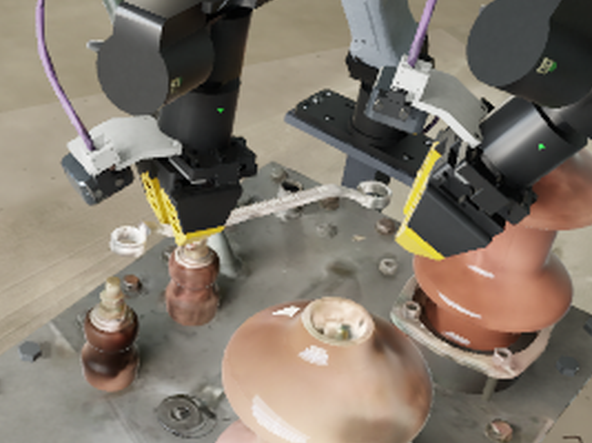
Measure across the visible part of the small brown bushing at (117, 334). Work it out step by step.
True span: about 4.4 cm
Opposite edges: (84, 334), (136, 334)
Span in pixels = 136 - 84 = 52 px
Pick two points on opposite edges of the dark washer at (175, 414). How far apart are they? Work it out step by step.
True span: about 4.2 cm
Opposite edges: (157, 414), (207, 414)
Span in pixels = 207 - 157 = 50 px
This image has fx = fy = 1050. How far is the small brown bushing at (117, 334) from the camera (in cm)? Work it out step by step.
Depth = focal length * true span / span in pixels = 1050 * 4.4 / 52 = 88.8 cm
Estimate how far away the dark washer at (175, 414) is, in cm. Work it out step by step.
Depth = focal length * true span / span in pixels = 1050 * 4.2 / 50 = 88.2 cm
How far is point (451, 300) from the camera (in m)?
0.872
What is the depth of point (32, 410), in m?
0.877
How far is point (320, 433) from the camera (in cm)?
60.5
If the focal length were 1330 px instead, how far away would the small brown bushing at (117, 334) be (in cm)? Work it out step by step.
Depth = focal length * true span / span in pixels = 1330 * 4.4 / 52 = 112.5 cm
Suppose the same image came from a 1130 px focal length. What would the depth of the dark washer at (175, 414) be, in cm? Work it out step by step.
Depth = focal length * true span / span in pixels = 1130 * 4.2 / 50 = 94.9 cm
